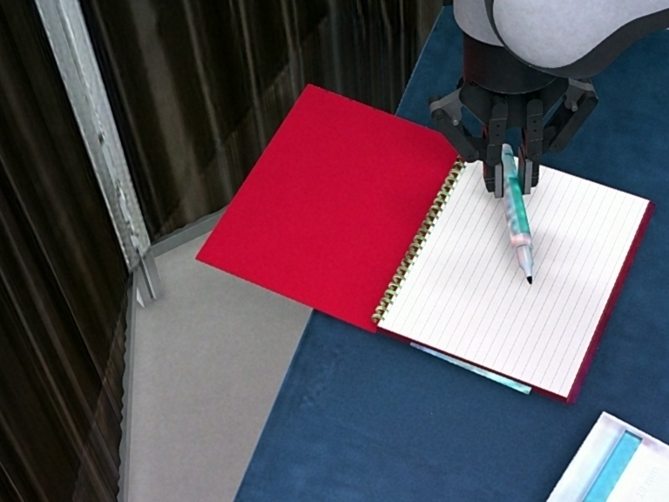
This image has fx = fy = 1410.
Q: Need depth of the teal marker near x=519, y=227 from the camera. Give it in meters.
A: 1.12 meters.
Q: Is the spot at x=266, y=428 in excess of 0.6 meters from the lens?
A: yes
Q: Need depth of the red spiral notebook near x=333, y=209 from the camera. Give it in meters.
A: I'd estimate 1.21 meters.
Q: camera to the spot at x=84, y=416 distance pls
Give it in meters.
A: Close to 1.60 meters.
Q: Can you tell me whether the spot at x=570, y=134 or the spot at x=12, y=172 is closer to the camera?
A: The spot at x=570, y=134 is closer.
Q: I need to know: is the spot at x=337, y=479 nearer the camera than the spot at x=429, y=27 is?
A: yes
